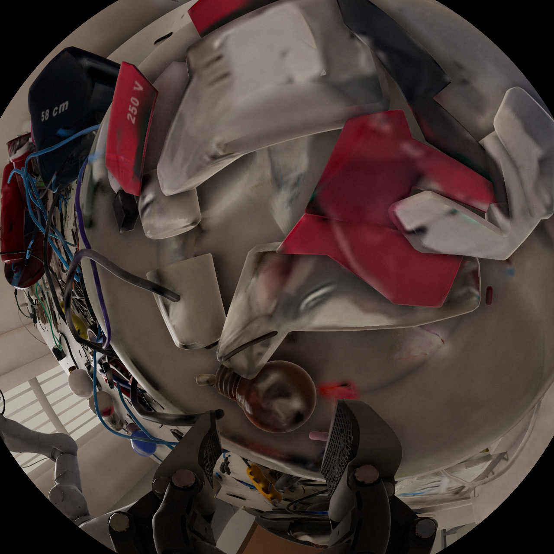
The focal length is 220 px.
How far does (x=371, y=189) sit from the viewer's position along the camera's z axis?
6.4cm

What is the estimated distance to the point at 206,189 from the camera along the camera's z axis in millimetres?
133

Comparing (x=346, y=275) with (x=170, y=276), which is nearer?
(x=346, y=275)

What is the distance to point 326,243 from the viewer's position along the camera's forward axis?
0.074 m

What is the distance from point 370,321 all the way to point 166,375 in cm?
14.1

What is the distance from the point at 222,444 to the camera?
12.1 centimetres

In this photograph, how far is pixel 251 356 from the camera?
0.099 metres

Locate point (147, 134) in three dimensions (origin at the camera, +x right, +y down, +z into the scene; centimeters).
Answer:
(-6.0, -6.6, 7.5)

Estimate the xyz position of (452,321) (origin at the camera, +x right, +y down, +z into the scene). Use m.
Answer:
(0.103, 0.026, 0.099)

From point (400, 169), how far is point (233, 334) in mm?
97

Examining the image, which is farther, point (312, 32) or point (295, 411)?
point (295, 411)

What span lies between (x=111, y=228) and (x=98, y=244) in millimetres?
16

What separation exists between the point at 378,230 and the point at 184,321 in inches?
4.04

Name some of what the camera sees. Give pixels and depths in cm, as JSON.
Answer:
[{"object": "yellow utility knife", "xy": [262, 487], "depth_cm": 16.9}, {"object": "dark flat scrap", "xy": [420, 90], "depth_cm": 4.4}, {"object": "red white packaging", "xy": [432, 223], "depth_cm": 5.6}]

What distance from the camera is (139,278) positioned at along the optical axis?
93 millimetres

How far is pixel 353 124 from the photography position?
5.7cm

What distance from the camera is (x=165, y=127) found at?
0.092m

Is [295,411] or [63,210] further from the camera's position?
[63,210]
